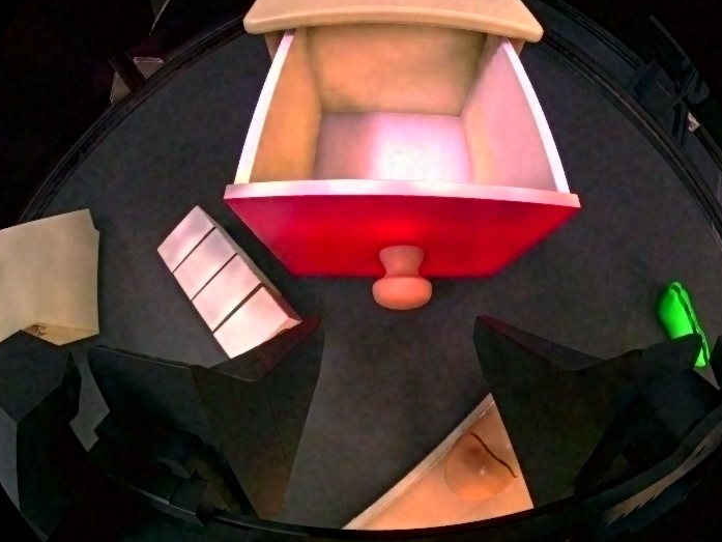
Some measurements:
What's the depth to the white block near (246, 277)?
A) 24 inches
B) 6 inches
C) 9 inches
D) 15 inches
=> B
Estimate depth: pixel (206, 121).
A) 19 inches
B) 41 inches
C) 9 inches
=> C
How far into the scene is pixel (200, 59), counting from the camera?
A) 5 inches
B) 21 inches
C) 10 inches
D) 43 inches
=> C
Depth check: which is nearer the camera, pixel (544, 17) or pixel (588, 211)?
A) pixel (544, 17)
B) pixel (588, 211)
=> B
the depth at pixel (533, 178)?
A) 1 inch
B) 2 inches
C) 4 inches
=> C
